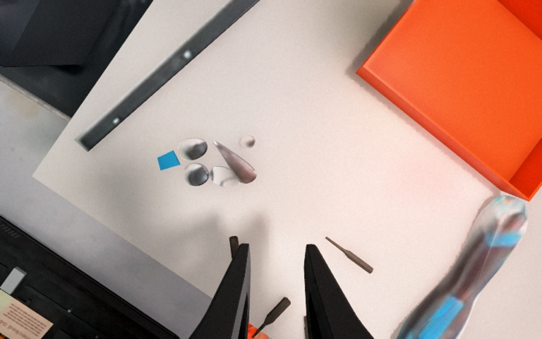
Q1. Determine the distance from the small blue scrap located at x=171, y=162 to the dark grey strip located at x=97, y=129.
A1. The straight-line distance between the small blue scrap located at x=171, y=162 and the dark grey strip located at x=97, y=129 is 0.038 m.

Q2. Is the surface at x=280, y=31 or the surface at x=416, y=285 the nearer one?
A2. In the comparison between the surface at x=280, y=31 and the surface at x=416, y=285, the closer to the camera is the surface at x=280, y=31.

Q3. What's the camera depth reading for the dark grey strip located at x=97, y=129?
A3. The camera is separated from the dark grey strip located at x=97, y=129 by 0.140 m.

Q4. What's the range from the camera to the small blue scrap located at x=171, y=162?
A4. Relative to the camera, the small blue scrap located at x=171, y=162 sits at a depth of 0.144 m.

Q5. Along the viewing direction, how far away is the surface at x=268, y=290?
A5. The distance from the camera to the surface at x=268, y=290 is 0.159 m.

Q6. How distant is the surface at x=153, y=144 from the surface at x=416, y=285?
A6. The surface at x=153, y=144 lies at a distance from the surface at x=416, y=285 of about 0.162 m.

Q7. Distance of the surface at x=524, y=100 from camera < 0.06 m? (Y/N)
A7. N.

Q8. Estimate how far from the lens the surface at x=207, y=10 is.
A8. Seen from the camera, the surface at x=207, y=10 lies at a depth of 0.135 m.

